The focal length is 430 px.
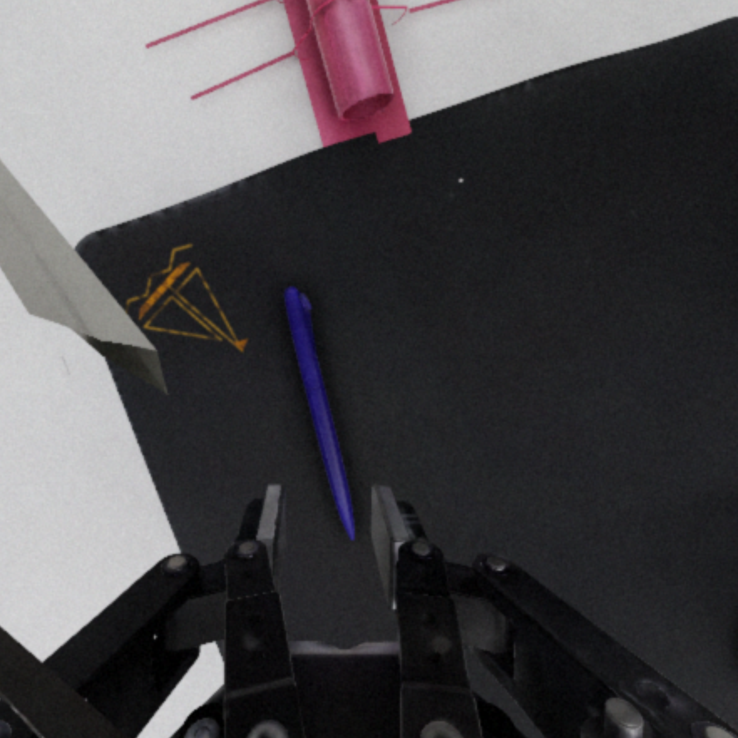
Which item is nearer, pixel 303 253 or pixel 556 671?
pixel 556 671

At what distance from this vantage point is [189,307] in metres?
0.21

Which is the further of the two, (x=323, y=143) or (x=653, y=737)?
(x=323, y=143)

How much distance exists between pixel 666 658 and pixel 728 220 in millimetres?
251

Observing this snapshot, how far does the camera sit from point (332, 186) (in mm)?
208

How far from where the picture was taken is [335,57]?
17.4 cm

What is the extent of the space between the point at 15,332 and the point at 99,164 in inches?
3.88

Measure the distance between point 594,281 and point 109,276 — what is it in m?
0.25

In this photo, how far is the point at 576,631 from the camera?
10.6cm

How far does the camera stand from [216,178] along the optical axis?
20.0 centimetres

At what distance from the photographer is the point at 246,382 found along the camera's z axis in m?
0.22

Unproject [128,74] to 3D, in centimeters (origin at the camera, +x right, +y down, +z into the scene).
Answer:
(-12.0, -14.7, 18.2)

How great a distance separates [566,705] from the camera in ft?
0.34

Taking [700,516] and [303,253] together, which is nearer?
[303,253]

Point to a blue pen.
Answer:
(298,307)

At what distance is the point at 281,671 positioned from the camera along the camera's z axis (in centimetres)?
8.2

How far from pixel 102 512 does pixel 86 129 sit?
0.20 m

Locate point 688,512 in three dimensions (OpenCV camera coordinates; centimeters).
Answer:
(17.3, 7.6, 27.9)
